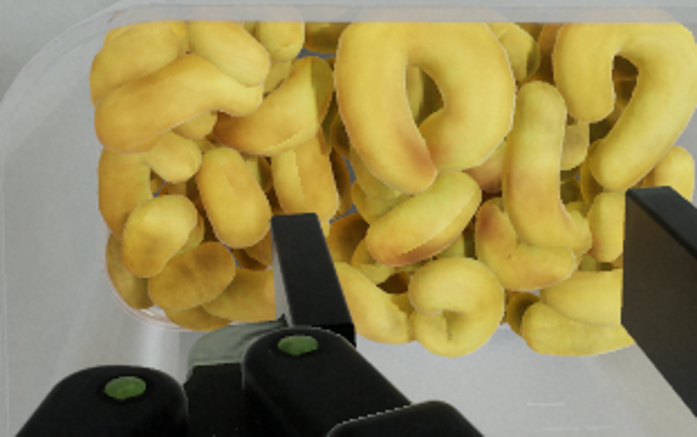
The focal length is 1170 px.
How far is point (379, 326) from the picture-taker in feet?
0.974

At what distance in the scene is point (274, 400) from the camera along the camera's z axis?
11.6cm

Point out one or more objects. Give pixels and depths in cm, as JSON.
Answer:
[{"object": "puff", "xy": [453, 68], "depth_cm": 25.5}]

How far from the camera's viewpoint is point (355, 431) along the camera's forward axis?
100mm

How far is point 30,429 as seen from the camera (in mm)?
110

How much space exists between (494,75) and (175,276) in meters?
0.093

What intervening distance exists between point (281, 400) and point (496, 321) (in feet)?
0.597

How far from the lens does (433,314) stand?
11.52 inches

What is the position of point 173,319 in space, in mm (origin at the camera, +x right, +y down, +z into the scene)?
(-45, 26, 299)

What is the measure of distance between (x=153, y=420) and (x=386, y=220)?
0.175 m

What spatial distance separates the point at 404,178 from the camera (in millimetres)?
262

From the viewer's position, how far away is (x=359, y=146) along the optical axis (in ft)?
0.854

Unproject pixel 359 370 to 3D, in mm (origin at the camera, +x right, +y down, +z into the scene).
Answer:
(1, 15, 119)

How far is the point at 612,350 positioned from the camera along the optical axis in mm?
302
